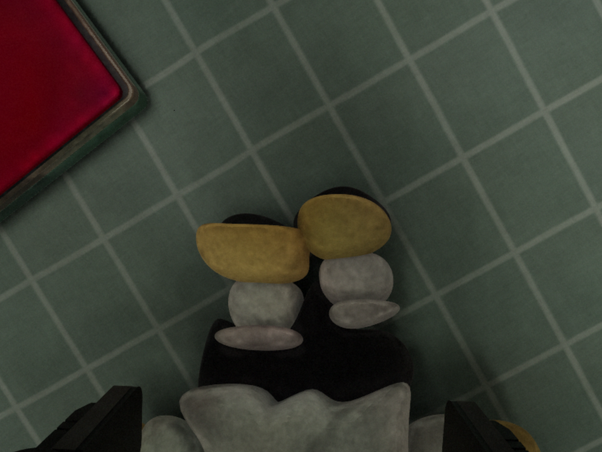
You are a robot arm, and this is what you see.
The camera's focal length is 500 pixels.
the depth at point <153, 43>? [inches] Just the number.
8.4
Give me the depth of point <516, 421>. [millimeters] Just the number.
218
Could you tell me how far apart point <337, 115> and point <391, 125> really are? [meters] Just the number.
0.023
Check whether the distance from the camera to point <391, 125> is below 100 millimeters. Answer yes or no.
No.
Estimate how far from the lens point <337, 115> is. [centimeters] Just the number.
21.2
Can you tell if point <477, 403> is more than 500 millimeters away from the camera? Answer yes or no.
No.
